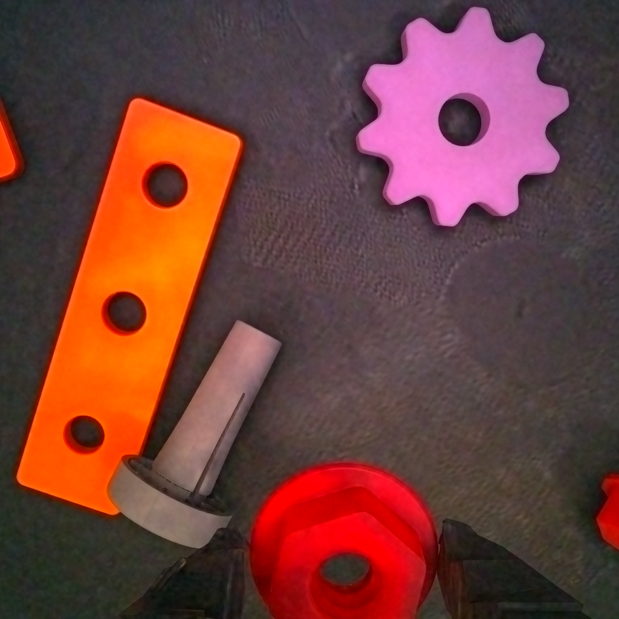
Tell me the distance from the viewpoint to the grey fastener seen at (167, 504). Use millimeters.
166 mm
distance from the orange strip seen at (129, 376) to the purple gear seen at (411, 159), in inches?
3.7 in
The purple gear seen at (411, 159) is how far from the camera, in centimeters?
17.8 cm
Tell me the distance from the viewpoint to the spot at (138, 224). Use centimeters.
18.3 cm
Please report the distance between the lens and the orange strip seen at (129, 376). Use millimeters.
189 mm
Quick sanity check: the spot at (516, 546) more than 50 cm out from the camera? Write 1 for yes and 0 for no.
0
